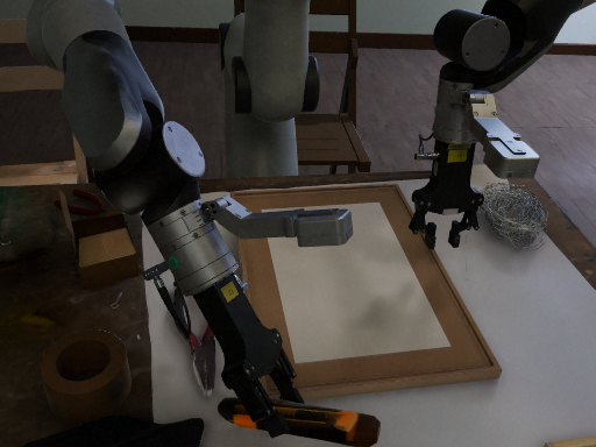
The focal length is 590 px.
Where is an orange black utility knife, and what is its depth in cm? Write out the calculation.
Pixel: (341, 426)
Edges: (320, 439), (326, 407)
Span in the image = √((326 - 320)² + (439 - 407)²) = 33 px
Physical span ≈ 3.0 cm
Depth = focal length × physical span / span in the image = 590 × 3.0 / 33 = 53.6 cm
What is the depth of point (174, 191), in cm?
52.9
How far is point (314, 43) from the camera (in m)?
1.846
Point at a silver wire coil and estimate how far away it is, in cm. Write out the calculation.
Pixel: (534, 207)
Edges: (486, 185), (537, 236)
Span in the image = √((537 - 486)² + (236 - 185)²) = 72 px
Physical span ≈ 11.3 cm
Depth = focal length × physical span / span in the image = 590 × 11.3 / 72 = 92.6 cm
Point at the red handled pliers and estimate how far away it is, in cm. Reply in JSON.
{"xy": [79, 192], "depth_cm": 90.5}
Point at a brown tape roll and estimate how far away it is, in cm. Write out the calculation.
Pixel: (70, 397)
Edges: (73, 333), (100, 417)
Span in the image = √((100 - 73)² + (417 - 333)²) = 88 px
Physical span ≈ 9.4 cm
Depth = focal length × physical span / span in the image = 590 × 9.4 / 88 = 63.0 cm
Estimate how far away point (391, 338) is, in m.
0.698
